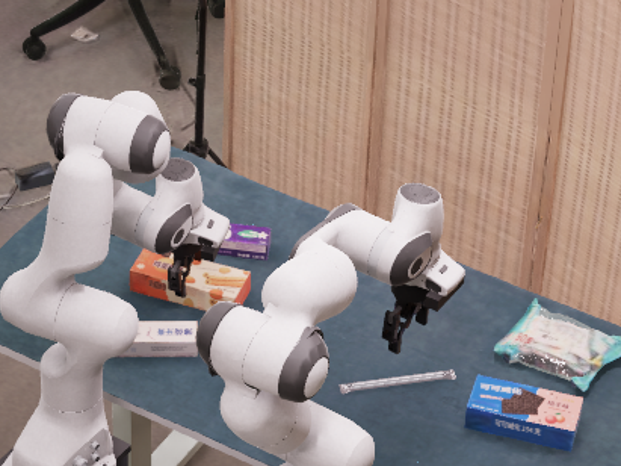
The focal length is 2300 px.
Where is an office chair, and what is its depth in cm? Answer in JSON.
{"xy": [30, 47], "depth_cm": 635.3}
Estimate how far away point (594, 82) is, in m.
4.874
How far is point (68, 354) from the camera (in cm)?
404.7
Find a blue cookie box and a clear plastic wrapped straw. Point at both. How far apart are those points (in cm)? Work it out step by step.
Blue cookie box: at (540, 412), depth ~ 435.6 cm
Clear plastic wrapped straw: at (434, 377), depth ~ 447.5 cm
Offset across the image ~ 20.9 cm
Depth offset = 447.5 - 435.6 = 11.9 cm
Straight-line distance = sqrt(offset across the image**2 + depth offset**2) = sqrt(20.9**2 + 11.9**2) = 24.1 cm
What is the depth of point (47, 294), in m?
3.992
